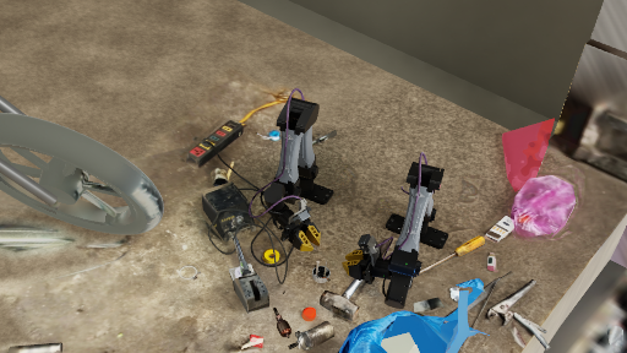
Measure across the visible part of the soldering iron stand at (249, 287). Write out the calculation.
True size ≈ 11.7 cm
Opposite edges: (242, 273), (260, 309)
Size in pixels = √((260 − 242)² + (309 − 273)²) = 40 px
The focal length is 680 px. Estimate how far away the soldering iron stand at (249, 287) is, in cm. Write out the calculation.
Distance from the camera = focal length × true size / size in pixels = 680 × 11.7 / 40 = 198.9 cm
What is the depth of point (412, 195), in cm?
183.0
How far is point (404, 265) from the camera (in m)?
1.825
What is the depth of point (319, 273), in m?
2.059
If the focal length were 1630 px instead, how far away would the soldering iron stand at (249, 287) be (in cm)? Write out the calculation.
Distance from the camera = focal length × true size / size in pixels = 1630 × 11.7 / 40 = 476.8 cm
